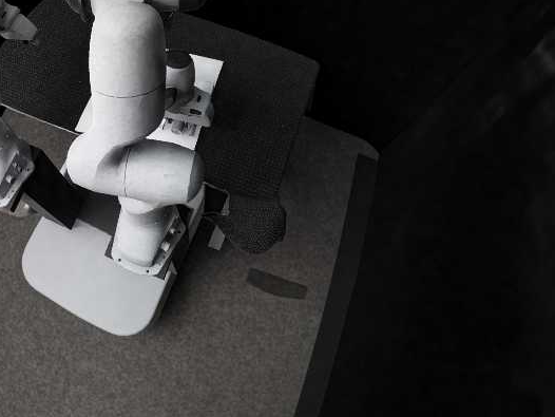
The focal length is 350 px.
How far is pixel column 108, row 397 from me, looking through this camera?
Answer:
1.37 m.
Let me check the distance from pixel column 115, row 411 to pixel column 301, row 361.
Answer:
0.95 m.
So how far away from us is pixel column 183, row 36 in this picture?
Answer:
1.12 m.
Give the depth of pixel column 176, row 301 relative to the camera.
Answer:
1.60 m.
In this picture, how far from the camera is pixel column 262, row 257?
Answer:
1.76 m.
